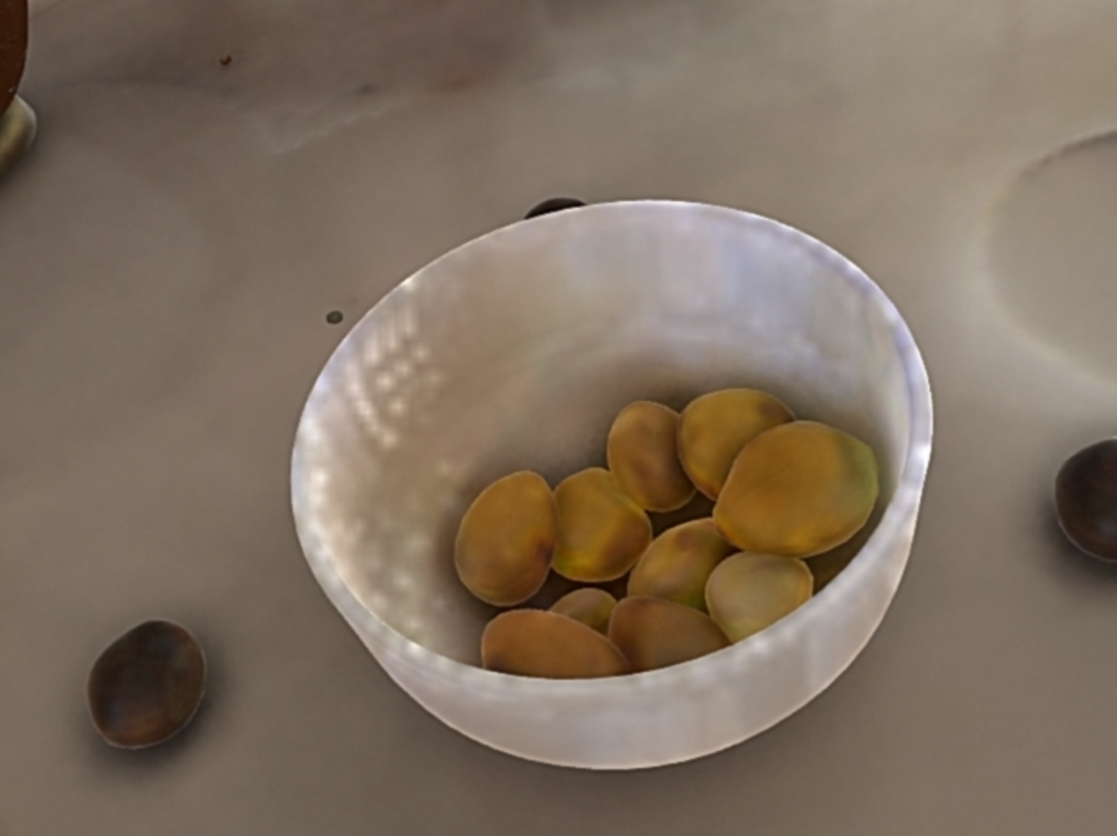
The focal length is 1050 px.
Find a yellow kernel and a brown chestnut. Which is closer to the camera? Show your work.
Yellow kernel: at (778, 474), depth ~ 19.8 cm
Brown chestnut: at (151, 663), depth ~ 22.9 cm
Depths: 19.8 < 22.9
Closer: yellow kernel
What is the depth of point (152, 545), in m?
0.275
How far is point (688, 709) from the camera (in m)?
0.156
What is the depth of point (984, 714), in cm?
20.5
